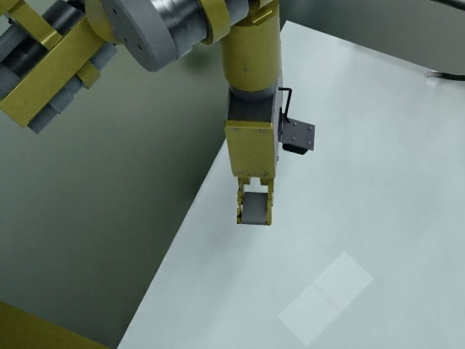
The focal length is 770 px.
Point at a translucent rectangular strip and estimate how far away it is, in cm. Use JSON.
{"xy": [343, 278], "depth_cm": 90.0}
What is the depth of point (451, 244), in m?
0.93
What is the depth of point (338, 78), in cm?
104.7
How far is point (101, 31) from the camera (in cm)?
65.8
